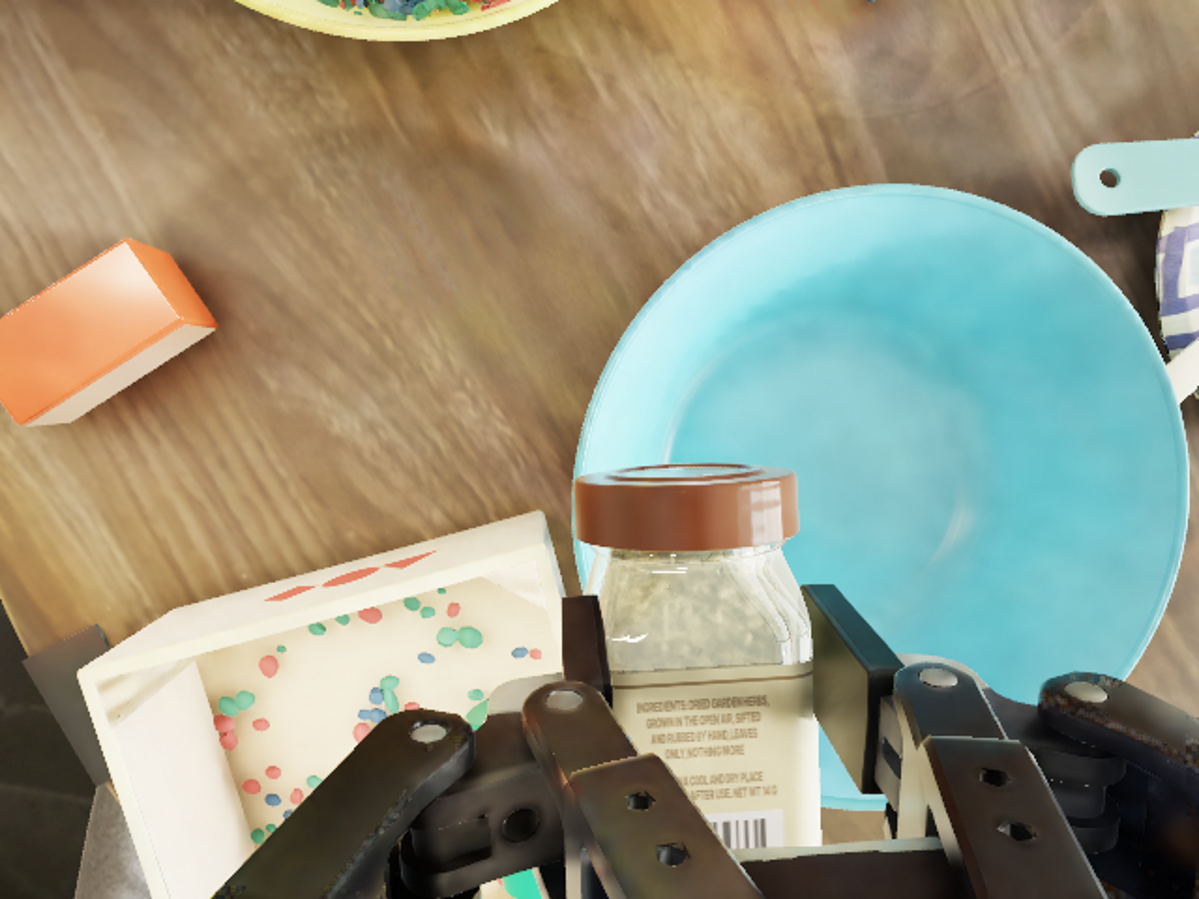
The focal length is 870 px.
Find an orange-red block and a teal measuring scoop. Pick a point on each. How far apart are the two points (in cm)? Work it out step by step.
Orange-red block: pixel (109, 328), depth ≈ 26.1 cm
Teal measuring scoop: pixel (1158, 184), depth ≈ 26.8 cm
Gap in the image plane ≈ 32.3 cm
Depth gap = 26.8 − 26.1 = 0.7 cm
Straight-line distance = √(gap in the image plane² + depth gap²) = √(32.3² + 0.7²) = 32.3 cm
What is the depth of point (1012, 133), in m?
0.306
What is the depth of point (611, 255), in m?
0.299
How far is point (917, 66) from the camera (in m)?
0.301
